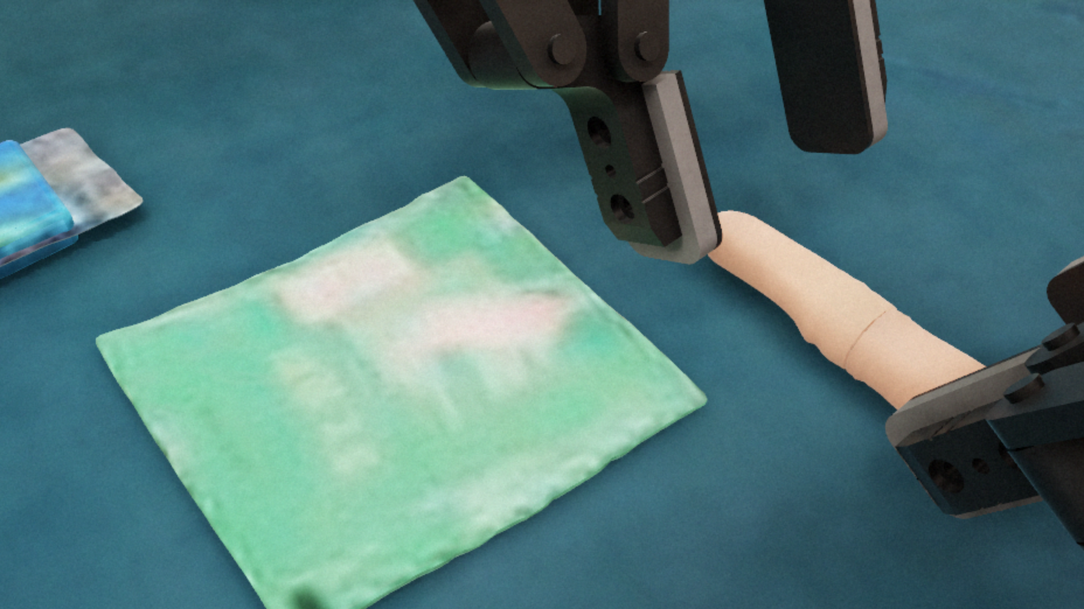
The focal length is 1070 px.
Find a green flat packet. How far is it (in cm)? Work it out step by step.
Position in the image: (457, 337)
Edges: (192, 496), (575, 276)
Size in the image = √((575 − 192)² + (496 − 276)²) = 442 px
Actual size ≈ 9.7 cm
Depth = focal length × actual size ÷ size in the image = 1070 × 9.7 ÷ 442 = 23.5 cm
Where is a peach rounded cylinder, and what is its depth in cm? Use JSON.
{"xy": [803, 277], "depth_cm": 23.1}
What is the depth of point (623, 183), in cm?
20.4
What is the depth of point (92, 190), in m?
0.257
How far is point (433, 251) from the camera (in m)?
0.248
